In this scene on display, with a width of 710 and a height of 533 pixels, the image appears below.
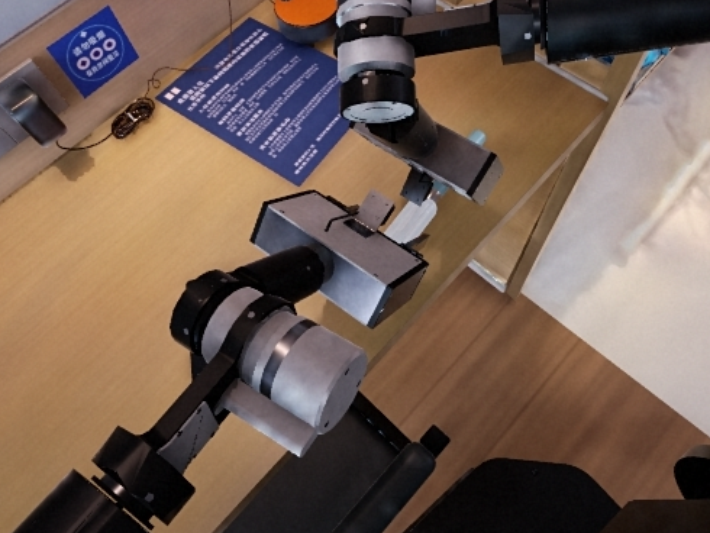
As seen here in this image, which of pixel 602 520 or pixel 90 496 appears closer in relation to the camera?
pixel 90 496

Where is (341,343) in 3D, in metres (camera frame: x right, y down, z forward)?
(-0.008, 0.045, 0.321)

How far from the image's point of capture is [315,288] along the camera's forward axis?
0.439m

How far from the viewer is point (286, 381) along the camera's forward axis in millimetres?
310

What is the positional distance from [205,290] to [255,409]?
80 mm

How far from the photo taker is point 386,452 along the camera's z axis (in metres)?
0.910

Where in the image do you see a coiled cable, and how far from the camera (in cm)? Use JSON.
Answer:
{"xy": [119, 129], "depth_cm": 77.7}

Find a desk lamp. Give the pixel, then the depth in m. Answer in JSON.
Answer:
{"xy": [305, 19], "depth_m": 0.789}

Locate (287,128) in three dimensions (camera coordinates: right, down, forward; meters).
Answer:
(-0.096, -0.198, 0.765)

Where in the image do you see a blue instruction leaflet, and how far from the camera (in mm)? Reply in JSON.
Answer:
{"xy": [270, 80], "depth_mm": 802}

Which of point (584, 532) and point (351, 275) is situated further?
point (584, 532)

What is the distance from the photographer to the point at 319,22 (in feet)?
2.573

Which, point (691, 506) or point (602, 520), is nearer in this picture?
point (691, 506)

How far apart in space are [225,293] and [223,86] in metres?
0.551

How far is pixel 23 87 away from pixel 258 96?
300 millimetres

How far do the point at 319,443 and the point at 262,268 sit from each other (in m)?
0.606

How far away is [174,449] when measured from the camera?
0.980 feet

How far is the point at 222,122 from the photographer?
2.553 ft

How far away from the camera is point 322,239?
465 mm

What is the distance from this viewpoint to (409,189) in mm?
590

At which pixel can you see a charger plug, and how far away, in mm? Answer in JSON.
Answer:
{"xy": [28, 113], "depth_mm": 644}
